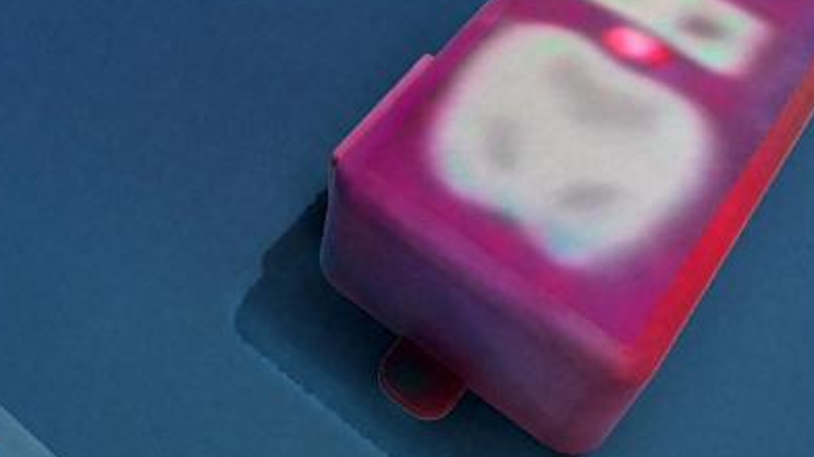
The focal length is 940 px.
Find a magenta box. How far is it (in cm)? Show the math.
Location: (644, 30)
Opposite edges: (419, 58), (730, 248)
Span in pixels = √((730 - 419)² + (248 - 58)²) = 364 px
Physical span ≈ 5.6 cm
Depth = focal length × physical span / span in pixels = 940 × 5.6 / 364 = 14.5 cm
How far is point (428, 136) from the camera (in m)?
0.146
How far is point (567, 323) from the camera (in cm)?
13.1
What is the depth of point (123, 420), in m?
0.154
